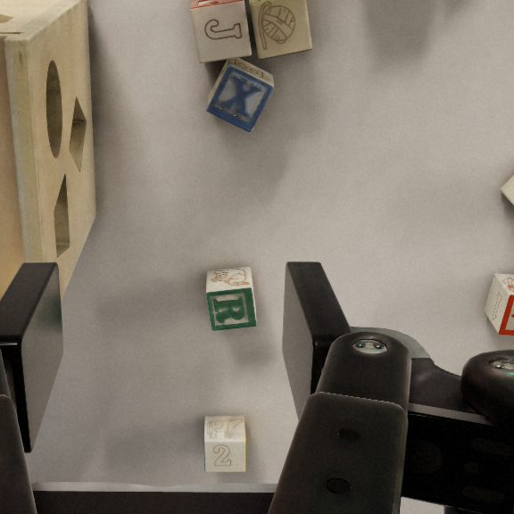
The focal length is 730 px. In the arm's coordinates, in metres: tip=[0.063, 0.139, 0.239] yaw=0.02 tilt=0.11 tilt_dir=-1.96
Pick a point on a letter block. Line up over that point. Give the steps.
Letter block: at (220, 21)
Spot straight below the gripper: (207, 50)
Error right in the image ≈ 0.007 m
Error up in the image ≈ 0.015 m
Image right, in the arm's axes = (cos(yaw), sin(yaw)) = (cos(0.02), sin(0.02)) = (1.000, 0.020)
Image up, in the arm's axes = (-sin(yaw), cos(yaw)) = (-0.020, 1.000)
Move = error right · image right + error up · image up = 0.007 · (1.000, 0.020) + 0.015 · (-0.020, 1.000) = (0.007, 0.015) m
New position = tip + move = (0.063, 0.139) + (0.007, 0.015) = (0.070, 0.154) m
Length of the move = √(0.007² + 0.015²) = 0.017 m
Already lined up (within 0.02 m)? 0.017 < 0.02, so yes
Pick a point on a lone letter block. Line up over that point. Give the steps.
Lone letter block: at (227, 298)
Spot straight below the gripper: (207, 50)
Error right in the image ≈ 0.015 m
Error up in the image ≈ -0.158 m
Image right, in the arm's axes = (cos(yaw), sin(yaw)) = (cos(0.02), sin(0.02)) = (1.000, 0.020)
Image up, in the arm's axes = (-sin(yaw), cos(yaw)) = (-0.020, 1.000)
Move = error right · image right + error up · image up = 0.015 · (1.000, 0.020) + (-0.158) · (-0.020, 1.000) = (0.018, -0.158) m
New position = tip + move = (0.063, 0.139) + (0.018, -0.158) = (0.081, -0.019) m
Length of the move = √(0.018² + (-0.158)²) = 0.159 m
Already lined up (within 0.02 m)? 0.159 ≥ 0.02, so no
